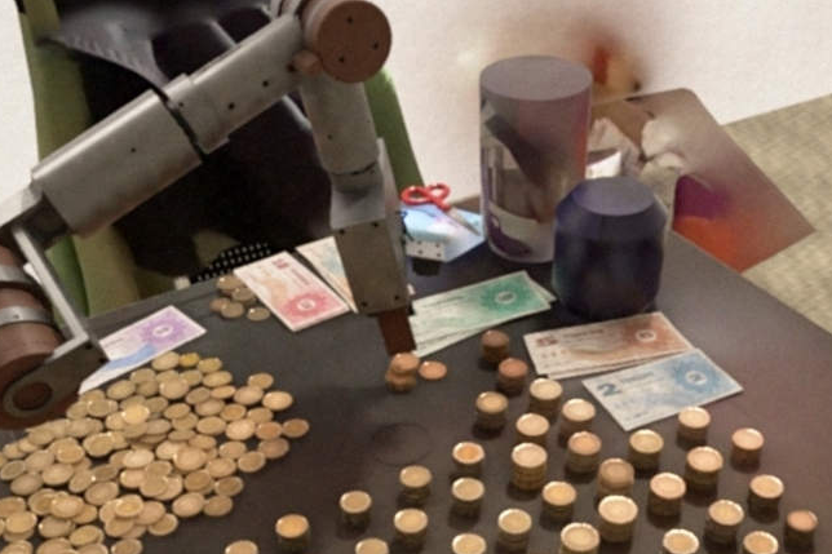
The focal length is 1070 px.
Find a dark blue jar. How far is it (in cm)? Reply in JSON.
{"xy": [605, 212], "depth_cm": 102.1}
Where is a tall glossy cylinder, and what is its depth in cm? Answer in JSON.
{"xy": [536, 163], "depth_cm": 109.5}
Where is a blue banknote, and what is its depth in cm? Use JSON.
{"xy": [623, 394], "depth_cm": 99.9}
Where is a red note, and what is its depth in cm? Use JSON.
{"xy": [269, 282], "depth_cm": 115.0}
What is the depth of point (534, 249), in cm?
116.3
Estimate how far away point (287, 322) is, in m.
1.09
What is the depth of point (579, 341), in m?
1.06
